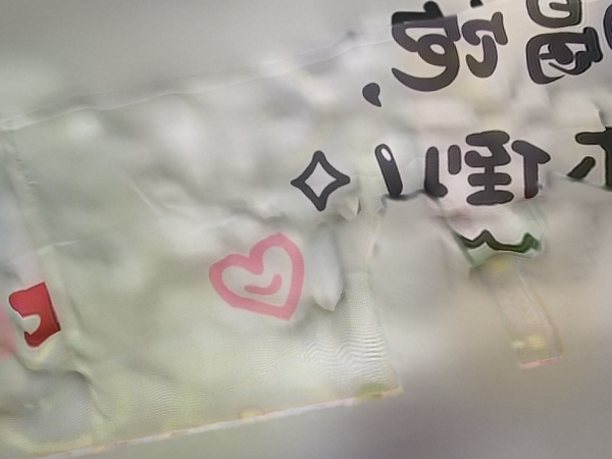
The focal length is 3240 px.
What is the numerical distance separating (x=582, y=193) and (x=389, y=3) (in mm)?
346

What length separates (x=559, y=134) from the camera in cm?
392.7

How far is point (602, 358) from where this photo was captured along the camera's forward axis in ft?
13.21

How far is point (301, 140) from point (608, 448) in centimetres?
58.4

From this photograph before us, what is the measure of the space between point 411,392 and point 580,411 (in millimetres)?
218

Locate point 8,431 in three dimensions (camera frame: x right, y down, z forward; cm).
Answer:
(-37.3, 25.4, 406.8)

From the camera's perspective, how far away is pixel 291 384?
13.256ft

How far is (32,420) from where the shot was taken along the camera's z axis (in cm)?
406.0

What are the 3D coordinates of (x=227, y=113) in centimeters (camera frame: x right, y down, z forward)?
(-9.4, -13.9, 390.2)

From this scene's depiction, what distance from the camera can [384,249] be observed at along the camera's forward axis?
3982 mm

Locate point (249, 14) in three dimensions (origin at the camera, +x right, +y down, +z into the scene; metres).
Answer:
(-0.067, -0.255, 3.846)

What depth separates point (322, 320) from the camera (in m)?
4.04

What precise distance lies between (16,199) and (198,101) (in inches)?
10.11

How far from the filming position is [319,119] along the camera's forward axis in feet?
12.81

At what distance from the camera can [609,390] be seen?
13.311ft

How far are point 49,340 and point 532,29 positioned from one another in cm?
71.4

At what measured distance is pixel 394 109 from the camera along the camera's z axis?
3.91m

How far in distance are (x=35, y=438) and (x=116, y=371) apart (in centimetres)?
13.6
